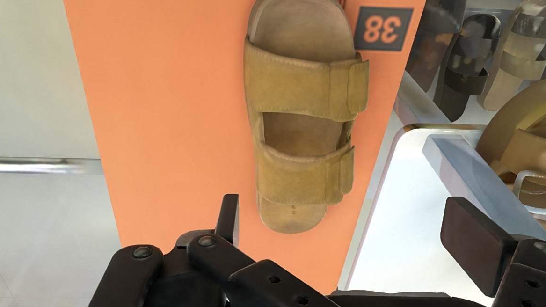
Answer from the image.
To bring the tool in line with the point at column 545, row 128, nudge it right.
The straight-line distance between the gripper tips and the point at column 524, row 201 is 0.283 metres.
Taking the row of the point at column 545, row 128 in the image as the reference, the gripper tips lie below it.
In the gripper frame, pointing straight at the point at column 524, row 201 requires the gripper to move down.
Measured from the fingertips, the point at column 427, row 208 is 0.282 metres away.
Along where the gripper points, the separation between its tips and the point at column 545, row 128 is 0.145 metres.
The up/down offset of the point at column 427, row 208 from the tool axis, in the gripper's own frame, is 0.108 metres down.
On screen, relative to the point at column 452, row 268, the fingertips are higher.
